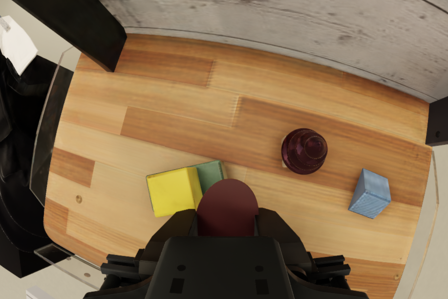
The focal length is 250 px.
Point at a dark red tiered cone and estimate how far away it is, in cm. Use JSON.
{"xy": [301, 159], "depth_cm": 15.0}
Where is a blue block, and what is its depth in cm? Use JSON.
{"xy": [372, 190], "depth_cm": 18.1}
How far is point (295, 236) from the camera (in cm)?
9.8
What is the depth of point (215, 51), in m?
0.221
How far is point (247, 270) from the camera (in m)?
0.047
